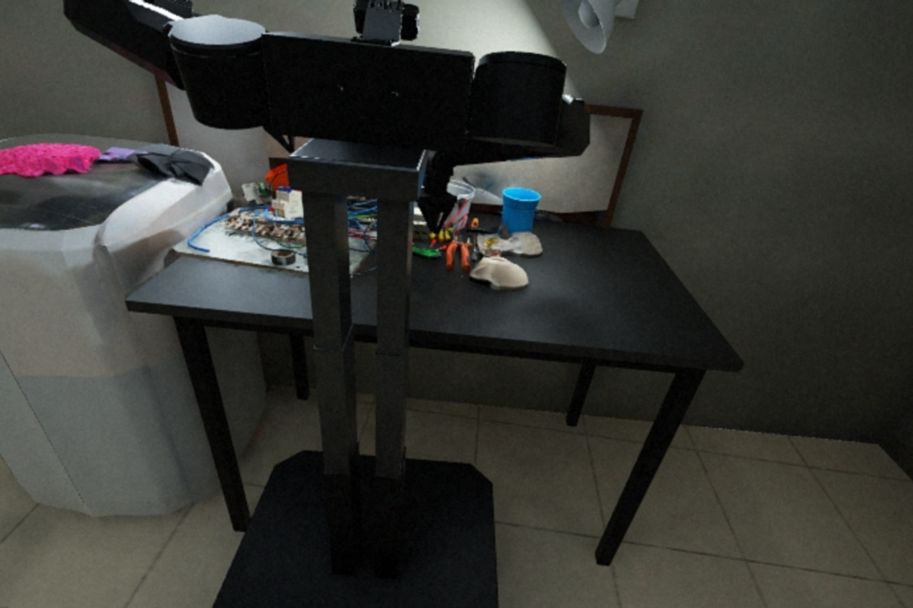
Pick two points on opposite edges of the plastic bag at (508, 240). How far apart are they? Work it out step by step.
True size ≈ 17.3 cm
Edges: (477, 238), (539, 242)
Size in the image = √((539 − 477)² + (242 − 238)²) = 62 px
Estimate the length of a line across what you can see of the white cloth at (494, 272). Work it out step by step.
True size ≈ 13.0 cm
Edges: (475, 265), (528, 284)
Size in the image = √((528 − 475)² + (284 − 265)²) = 56 px
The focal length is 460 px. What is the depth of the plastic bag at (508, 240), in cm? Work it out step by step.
Depth = focal length × true size / size in the image = 460 × 17.3 / 62 = 128.4 cm
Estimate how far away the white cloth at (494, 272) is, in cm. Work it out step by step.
Depth = focal length × true size / size in the image = 460 × 13.0 / 56 = 106.8 cm
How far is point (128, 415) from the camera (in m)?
1.139
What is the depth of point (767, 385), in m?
1.791
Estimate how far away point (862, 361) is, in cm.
171.3
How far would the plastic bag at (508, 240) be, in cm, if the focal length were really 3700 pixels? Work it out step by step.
Depth = focal length × true size / size in the image = 3700 × 17.3 / 62 = 1032.4 cm
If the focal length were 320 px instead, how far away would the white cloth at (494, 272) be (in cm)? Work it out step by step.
Depth = focal length × true size / size in the image = 320 × 13.0 / 56 = 74.3 cm
